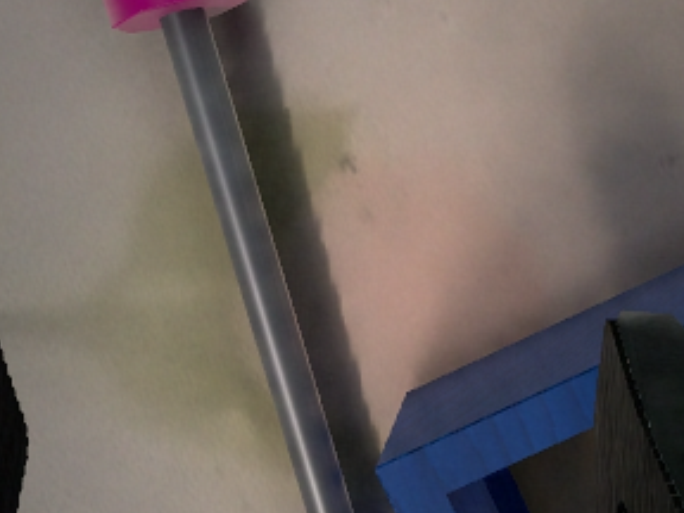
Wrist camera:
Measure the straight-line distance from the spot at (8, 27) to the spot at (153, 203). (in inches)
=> 1.3
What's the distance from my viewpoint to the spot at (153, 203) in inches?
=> 7.1
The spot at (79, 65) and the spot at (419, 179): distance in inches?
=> 2.1
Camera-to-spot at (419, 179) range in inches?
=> 6.9
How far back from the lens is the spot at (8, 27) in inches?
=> 7.2
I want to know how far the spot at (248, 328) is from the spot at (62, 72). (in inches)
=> 1.8
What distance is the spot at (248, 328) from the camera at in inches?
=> 7.1
